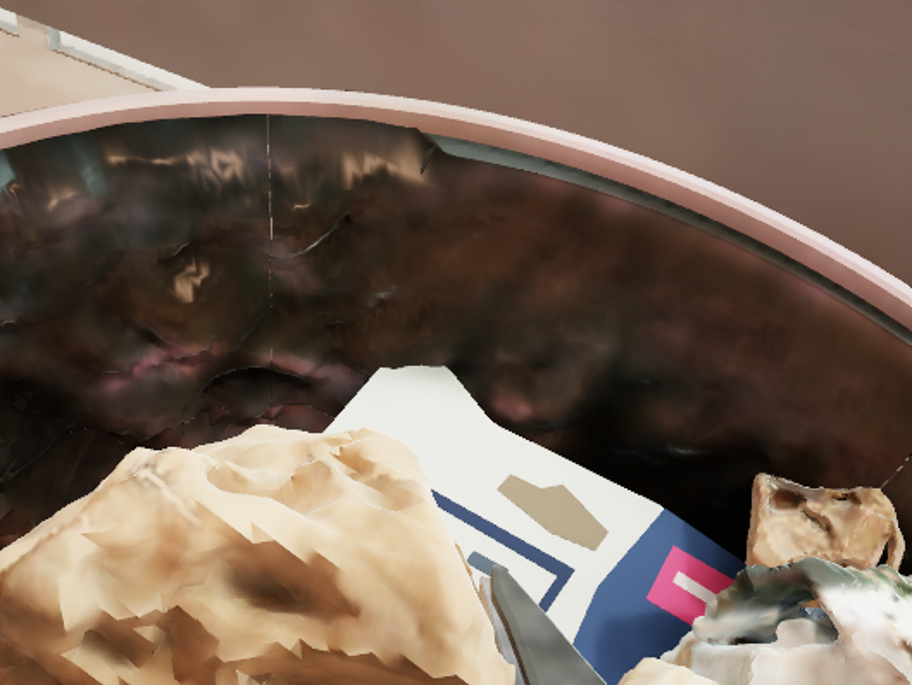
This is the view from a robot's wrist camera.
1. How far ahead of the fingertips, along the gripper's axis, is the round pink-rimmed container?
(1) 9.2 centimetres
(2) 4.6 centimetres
(1)
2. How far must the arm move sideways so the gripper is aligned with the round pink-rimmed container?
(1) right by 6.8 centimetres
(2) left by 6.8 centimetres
(1)
